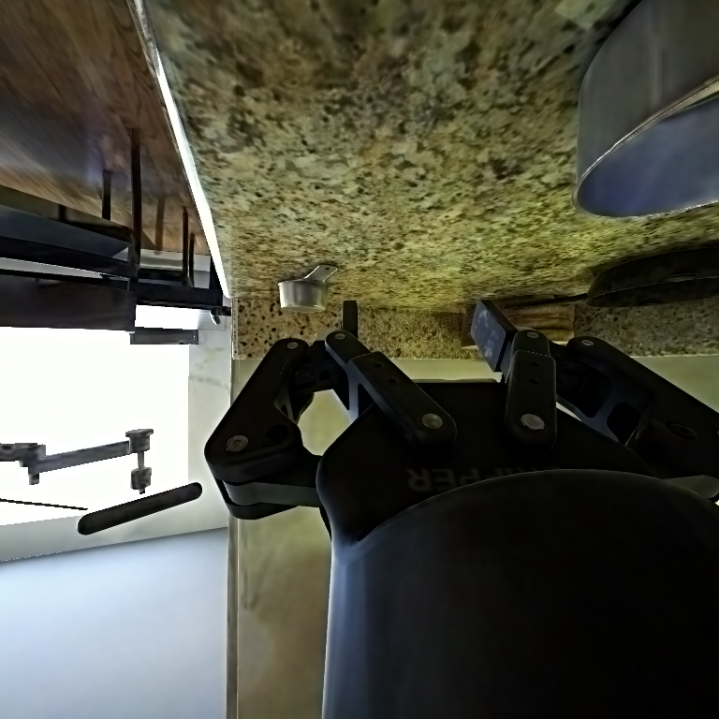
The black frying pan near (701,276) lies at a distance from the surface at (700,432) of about 34.4 centimetres.
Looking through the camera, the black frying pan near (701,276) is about 29.5 centimetres away.
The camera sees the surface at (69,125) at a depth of 127.1 centimetres.
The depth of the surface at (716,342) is 39.4 centimetres.
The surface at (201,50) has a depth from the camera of 11.5 centimetres.
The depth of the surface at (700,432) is 7.8 centimetres.
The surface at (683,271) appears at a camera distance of 30.3 centimetres.
